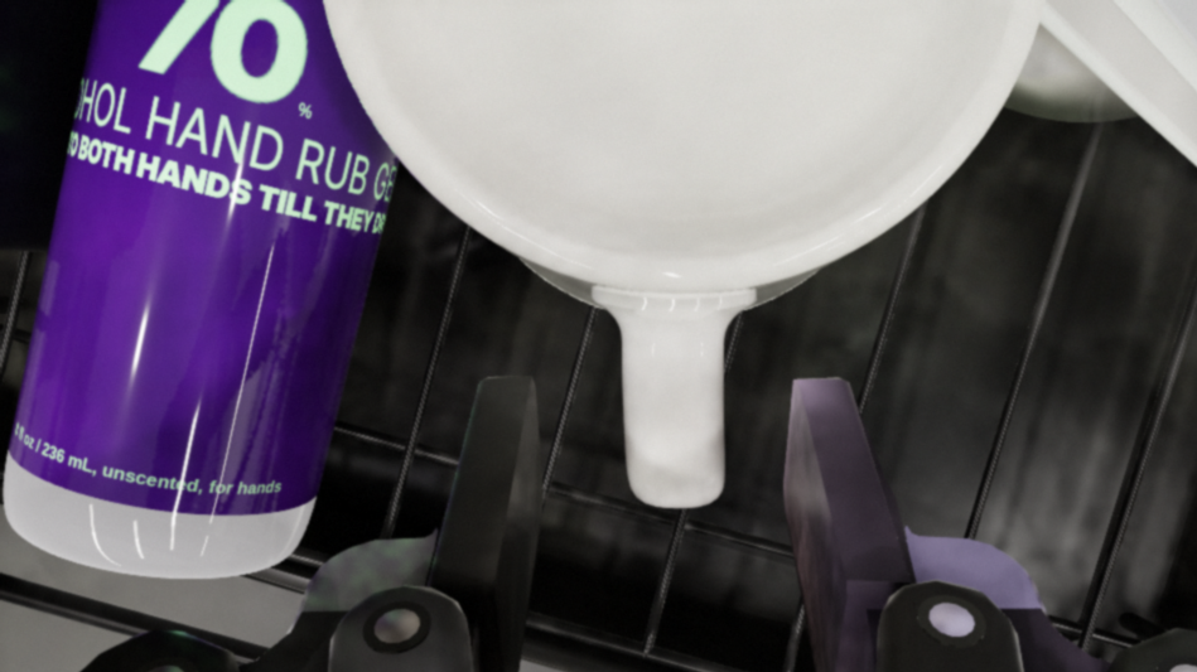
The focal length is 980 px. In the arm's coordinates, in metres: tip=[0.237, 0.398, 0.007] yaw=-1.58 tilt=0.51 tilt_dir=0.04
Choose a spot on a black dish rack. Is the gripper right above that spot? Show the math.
Black dish rack: pixel (549, 625)
Where the gripper would land: (666, 429)
Error right in the picture ≈ -0.023 m
Error up in the picture ≈ -0.044 m
Picture right, in the arm's axes = (cos(yaw), sin(yaw)) = (cos(-1.58), sin(-1.58)) = (-0.009, -1.000)
Picture up, in the arm's axes = (-sin(yaw), cos(yaw)) = (1.000, -0.009)
Move = error right × picture right + error up × picture up = -0.023 × (-0.009, -1.000) + (-0.044) × (1.000, -0.009) = (-0.044, 0.023) m
New position = tip + move = (0.237, 0.398) + (-0.044, 0.023) = (0.193, 0.421) m
Length of the move = √((-0.044)² + 0.023²) = 0.050 m
Lined up (within 0.02 m)? 0.050 ≥ 0.02, so no
